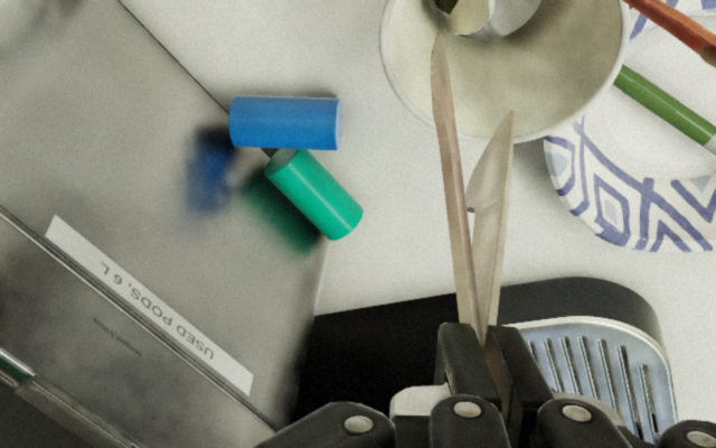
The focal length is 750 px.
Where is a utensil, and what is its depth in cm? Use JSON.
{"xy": [452, 171], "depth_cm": 19.9}
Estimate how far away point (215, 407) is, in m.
0.33
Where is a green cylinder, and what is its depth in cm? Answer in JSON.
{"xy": [286, 165], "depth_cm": 42.9}
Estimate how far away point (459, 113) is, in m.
0.31
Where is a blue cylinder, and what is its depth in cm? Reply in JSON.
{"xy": [322, 132], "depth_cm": 41.0}
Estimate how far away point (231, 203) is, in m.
0.41
